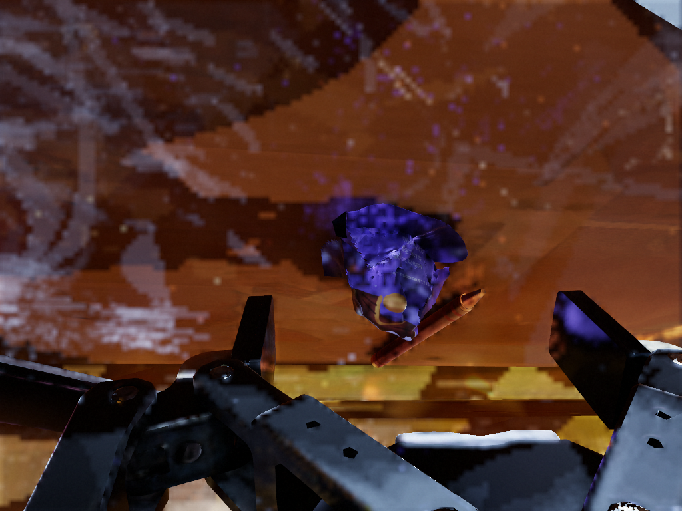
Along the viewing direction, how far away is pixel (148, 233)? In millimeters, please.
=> 184
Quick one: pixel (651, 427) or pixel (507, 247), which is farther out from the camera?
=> pixel (507, 247)
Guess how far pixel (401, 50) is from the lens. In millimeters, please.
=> 123
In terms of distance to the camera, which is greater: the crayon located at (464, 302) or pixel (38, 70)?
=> crayon located at (464, 302)
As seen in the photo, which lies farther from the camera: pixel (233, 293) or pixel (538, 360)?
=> pixel (538, 360)
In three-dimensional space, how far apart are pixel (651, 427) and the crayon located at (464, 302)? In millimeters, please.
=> 140
